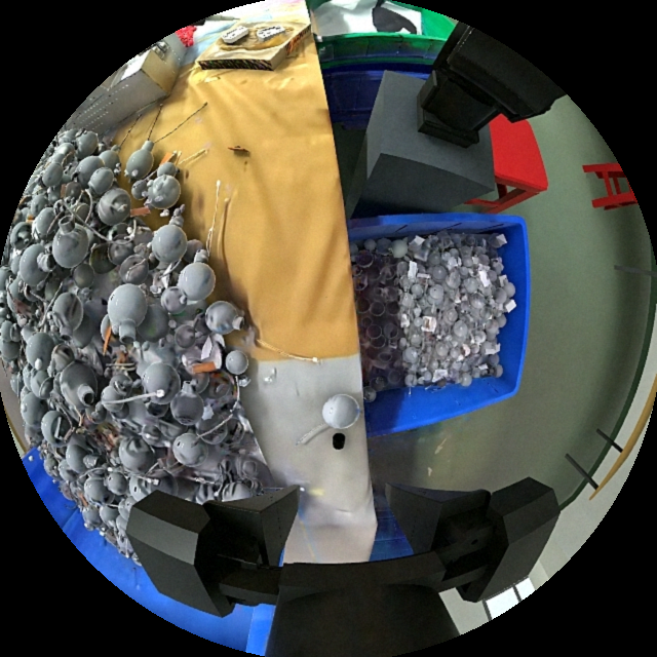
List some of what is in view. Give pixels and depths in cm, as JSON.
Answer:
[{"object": "large grey ball", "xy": [341, 409], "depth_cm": 20.7}]

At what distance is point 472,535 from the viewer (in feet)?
0.162

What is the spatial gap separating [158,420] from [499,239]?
634 millimetres

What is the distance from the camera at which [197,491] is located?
0.600 feet

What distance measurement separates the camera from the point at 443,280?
1.366 ft

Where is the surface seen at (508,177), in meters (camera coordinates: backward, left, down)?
(-0.384, -0.481, -0.404)

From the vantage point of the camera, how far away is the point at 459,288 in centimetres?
40.5

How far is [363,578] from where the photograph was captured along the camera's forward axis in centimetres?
3.7

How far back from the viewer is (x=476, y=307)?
15.34 inches

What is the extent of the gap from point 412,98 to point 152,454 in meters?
0.466

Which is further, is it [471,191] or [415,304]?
[415,304]

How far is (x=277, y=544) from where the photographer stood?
77 millimetres

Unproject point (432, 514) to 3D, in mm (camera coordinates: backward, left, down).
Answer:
(-73, -47, 84)

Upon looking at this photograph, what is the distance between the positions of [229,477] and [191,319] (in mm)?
193

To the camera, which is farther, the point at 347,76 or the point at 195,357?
the point at 347,76

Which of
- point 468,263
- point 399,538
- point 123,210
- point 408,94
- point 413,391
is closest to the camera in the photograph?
point 123,210

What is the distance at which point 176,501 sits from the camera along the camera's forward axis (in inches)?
2.42

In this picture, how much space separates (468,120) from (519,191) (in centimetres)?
69.5
